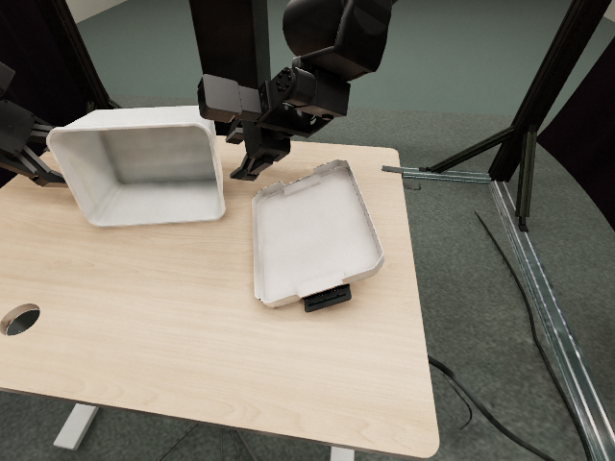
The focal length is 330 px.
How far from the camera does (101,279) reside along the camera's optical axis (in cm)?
48.2

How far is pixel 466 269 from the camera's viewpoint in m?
1.304

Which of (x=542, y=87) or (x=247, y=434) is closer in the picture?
(x=247, y=434)

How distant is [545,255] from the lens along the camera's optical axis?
1358mm

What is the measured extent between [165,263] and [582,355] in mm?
1251

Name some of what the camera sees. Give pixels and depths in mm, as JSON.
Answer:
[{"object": "white storage box", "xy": [162, 170], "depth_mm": 635}, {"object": "white box lid", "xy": [292, 221], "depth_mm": 548}]

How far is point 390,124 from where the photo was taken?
6.878 ft

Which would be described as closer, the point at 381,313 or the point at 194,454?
the point at 381,313

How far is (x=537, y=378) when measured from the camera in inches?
40.13

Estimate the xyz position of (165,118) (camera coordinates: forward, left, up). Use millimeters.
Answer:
(498, 221, 174)

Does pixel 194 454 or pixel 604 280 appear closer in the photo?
pixel 194 454

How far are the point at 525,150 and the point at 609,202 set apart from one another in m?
0.473

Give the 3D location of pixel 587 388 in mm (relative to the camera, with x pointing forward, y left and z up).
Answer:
(985, -808, -457)

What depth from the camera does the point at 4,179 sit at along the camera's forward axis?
4.815 ft

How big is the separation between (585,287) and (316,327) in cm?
130.0

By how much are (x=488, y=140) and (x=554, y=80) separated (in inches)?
12.94

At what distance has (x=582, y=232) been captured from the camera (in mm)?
1451

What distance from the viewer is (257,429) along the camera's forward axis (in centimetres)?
35.4
